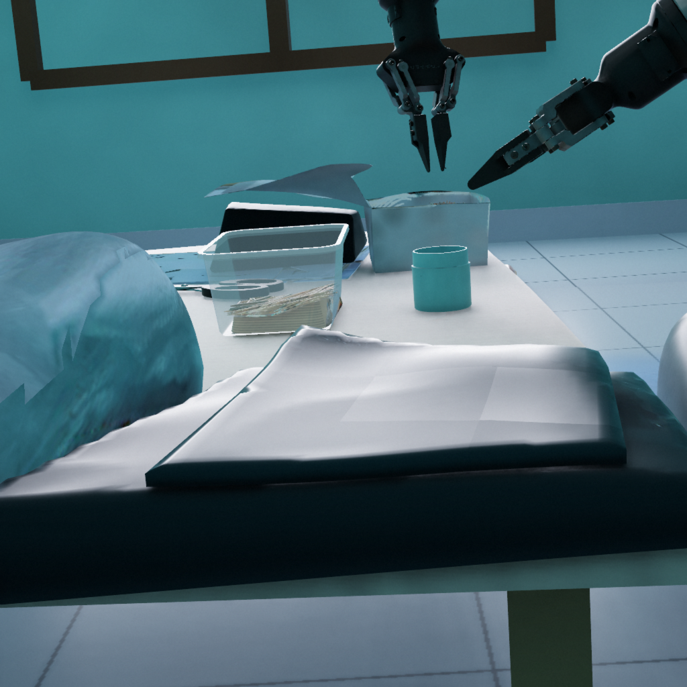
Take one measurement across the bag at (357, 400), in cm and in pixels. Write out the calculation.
Physical size ≈ 19.8 cm
Edge pixels: (220, 407), (613, 388)
Size in the image = √((613 - 220)² + (407 - 388)²) = 393 px
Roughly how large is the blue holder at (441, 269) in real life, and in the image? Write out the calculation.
Physical size ≈ 5.1 cm
Edge pixels: (412, 280), (470, 277)
Size in the image = √((470 - 412)² + (280 - 277)²) = 58 px
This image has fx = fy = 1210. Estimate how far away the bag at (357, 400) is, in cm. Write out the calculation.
Depth = focal length · physical size / size in the image = 1210 · 19.8 / 393 = 61.0 cm
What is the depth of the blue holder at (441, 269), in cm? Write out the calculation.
Depth = focal length · physical size / size in the image = 1210 · 5.1 / 58 = 106.4 cm
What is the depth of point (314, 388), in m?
0.65
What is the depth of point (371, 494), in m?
0.51
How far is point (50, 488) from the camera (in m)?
0.53
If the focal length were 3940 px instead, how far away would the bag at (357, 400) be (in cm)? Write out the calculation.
Depth = focal length · physical size / size in the image = 3940 · 19.8 / 393 = 198.5 cm
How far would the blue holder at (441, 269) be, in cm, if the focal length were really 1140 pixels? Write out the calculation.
Depth = focal length · physical size / size in the image = 1140 · 5.1 / 58 = 100.2 cm
